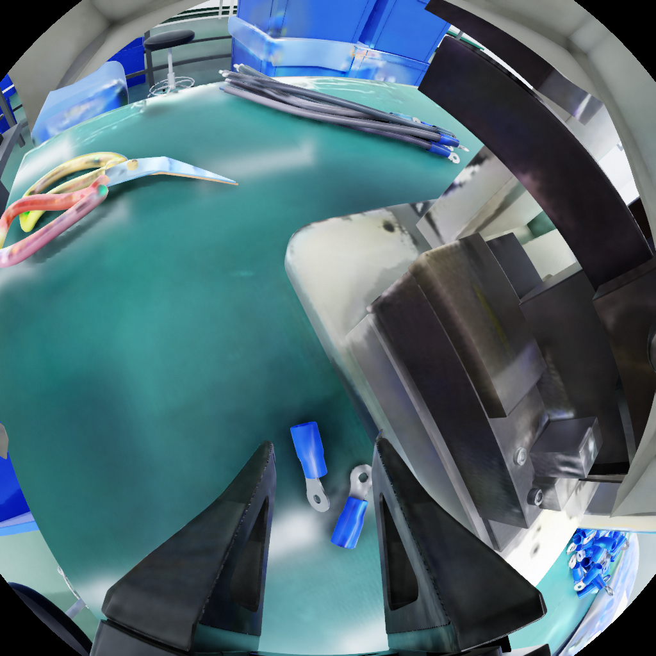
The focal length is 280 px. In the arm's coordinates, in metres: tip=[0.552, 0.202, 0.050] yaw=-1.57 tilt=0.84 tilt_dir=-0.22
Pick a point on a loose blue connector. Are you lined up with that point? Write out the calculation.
Loose blue connector: at (312, 442)
Going straight down, the gripper lands at: (313, 446)
Error right in the image ≈ 0.000 m
Error up in the image ≈ 0.001 m
Image right, in the arm's axes = (cos(yaw), sin(yaw)) = (cos(-1.57), sin(-1.57)) = (0.001, -1.000)
Image up, in the arm's axes = (-sin(yaw), cos(yaw)) = (1.000, 0.001)
Move = error right × image right + error up × image up = 0.000 × (0.001, -1.000) + 0.001 × (1.000, 0.001) = (0.001, 0.000) m
Goal = tip + move = (0.552, 0.202) + (0.001, 0.000) = (0.553, 0.202) m
Distance to move = √(0.001² + 0.000²) = 0.001 m
Lined up (within 0.02 m)? 0.001 < 0.02, so yes
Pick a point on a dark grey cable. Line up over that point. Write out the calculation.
Dark grey cable: at (360, 107)
Going straight down, the gripper lands at: (313, 446)
Error right in the image ≈ 0.030 m
Error up in the image ≈ 0.256 m
Image right, in the arm's axes = (cos(yaw), sin(yaw)) = (cos(-1.57), sin(-1.57)) = (0.001, -1.000)
Image up, in the arm's axes = (-sin(yaw), cos(yaw)) = (1.000, 0.001)
Move = error right × image right + error up × image up = 0.030 × (0.001, -1.000) + 0.256 × (1.000, 0.001) = (0.256, -0.030) m
Goal = tip + move = (0.552, 0.202) + (0.256, -0.030) = (0.808, 0.172) m
Distance to move = √(0.256² + (-0.030)²) = 0.258 m
Lined up to begin with (within 0.02 m)? 0.258 ≥ 0.02, so no
